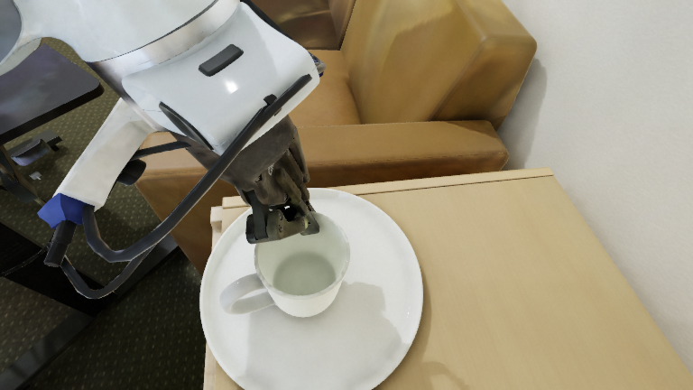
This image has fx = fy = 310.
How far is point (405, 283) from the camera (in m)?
0.396
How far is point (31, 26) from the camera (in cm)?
13.6
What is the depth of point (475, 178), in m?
0.513
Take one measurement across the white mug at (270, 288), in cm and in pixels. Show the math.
Physical size ≈ 13.1 cm
Endpoints: (228, 314), (349, 241)
Apparent size = √((349 - 228)² + (314 - 241)²) = 141 px
